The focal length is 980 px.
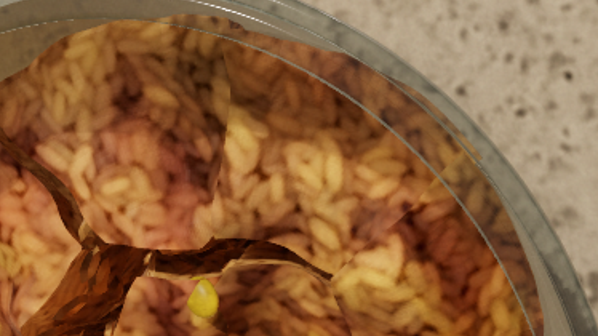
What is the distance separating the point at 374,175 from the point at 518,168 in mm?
71

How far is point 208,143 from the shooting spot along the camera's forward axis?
18.3cm

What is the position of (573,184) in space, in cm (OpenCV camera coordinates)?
(6.5, 0.4, 23.0)

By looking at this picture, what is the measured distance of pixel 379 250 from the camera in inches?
6.69

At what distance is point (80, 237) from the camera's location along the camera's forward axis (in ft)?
0.63

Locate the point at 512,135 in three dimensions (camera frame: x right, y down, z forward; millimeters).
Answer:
(51, -8, 233)

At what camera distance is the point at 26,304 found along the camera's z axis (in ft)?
0.60

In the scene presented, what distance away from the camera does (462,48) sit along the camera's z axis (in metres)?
0.23

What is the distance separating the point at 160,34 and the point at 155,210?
0.03 m

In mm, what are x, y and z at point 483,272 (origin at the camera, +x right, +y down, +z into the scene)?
(33, 19, 175)

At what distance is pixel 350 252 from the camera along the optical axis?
0.17m

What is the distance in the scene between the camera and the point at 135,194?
0.601 feet

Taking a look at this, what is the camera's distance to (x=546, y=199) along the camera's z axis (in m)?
0.23

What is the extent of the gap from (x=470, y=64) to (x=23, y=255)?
0.365ft

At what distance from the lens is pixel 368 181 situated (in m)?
0.17
